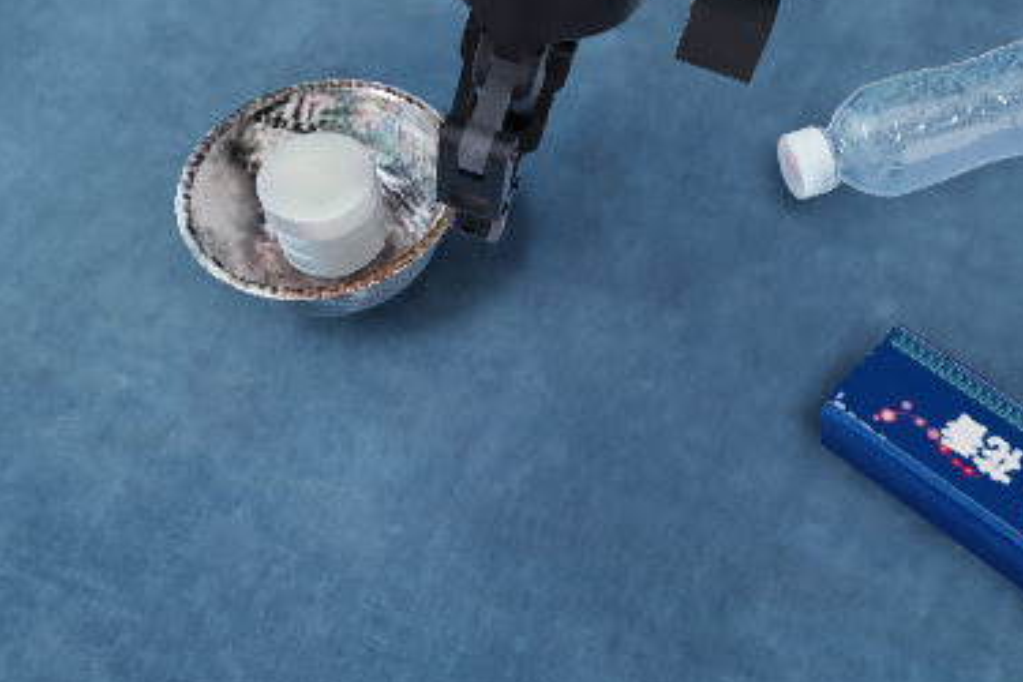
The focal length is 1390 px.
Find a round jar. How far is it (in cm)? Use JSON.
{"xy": [364, 238], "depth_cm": 64.9}
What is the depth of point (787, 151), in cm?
66.8
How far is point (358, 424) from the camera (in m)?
0.61
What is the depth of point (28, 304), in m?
0.66
